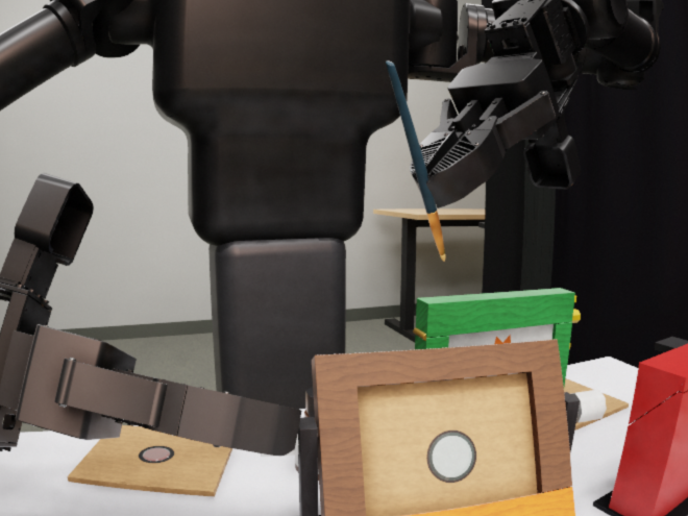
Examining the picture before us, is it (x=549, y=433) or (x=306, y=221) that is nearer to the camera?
(x=549, y=433)

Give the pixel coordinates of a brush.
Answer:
(426,200)

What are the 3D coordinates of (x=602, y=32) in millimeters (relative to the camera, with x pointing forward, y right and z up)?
(480, 272, 238)

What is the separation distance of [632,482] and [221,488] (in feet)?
1.01

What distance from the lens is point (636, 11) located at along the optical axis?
60.7 cm

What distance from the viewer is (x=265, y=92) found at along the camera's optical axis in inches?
23.74

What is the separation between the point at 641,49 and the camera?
1.890ft

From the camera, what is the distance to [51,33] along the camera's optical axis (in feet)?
1.69

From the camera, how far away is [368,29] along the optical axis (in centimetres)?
62.7

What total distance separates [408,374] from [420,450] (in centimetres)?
4.6

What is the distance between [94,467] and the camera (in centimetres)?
38.1

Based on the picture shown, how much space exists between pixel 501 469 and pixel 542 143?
32.4 centimetres

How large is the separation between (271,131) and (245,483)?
413 millimetres

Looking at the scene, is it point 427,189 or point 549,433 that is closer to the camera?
point 549,433

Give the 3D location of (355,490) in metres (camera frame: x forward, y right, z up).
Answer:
(0.274, 0.007, -0.128)

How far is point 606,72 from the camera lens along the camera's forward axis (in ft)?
2.27

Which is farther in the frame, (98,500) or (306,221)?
(306,221)

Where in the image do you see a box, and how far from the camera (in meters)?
[667, 467], 0.290 meters

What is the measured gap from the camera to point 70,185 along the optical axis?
11.66 inches
